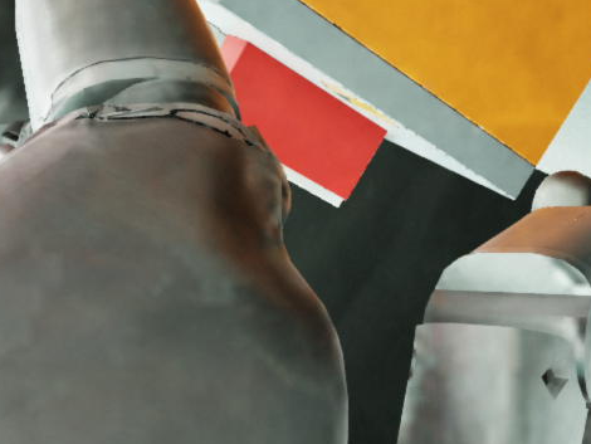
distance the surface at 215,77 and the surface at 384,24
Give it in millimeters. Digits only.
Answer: 56
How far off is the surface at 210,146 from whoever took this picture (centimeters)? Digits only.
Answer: 7
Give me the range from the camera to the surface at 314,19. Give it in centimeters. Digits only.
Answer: 13
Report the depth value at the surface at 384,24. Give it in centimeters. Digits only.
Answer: 13
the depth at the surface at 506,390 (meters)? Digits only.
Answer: 0.06
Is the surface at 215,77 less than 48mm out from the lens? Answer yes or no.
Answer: no
